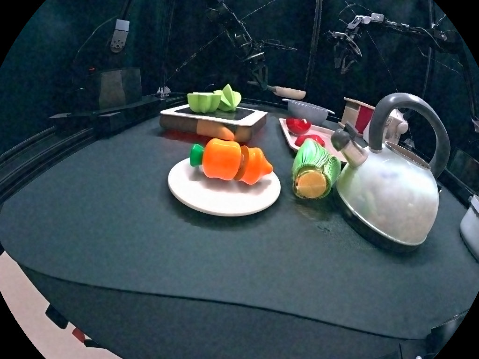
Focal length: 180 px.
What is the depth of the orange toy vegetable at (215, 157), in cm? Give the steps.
Actual size ≈ 3.4 cm
Edges: (212, 177), (218, 138)
Apparent size = √((218 - 212)² + (177 - 138)²) = 39 px
Depth = focal length × actual size / apparent size = 180 × 3.4 / 39 = 15.7 cm
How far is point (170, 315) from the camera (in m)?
0.066
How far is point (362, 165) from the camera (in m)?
0.132
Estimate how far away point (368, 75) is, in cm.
53.1
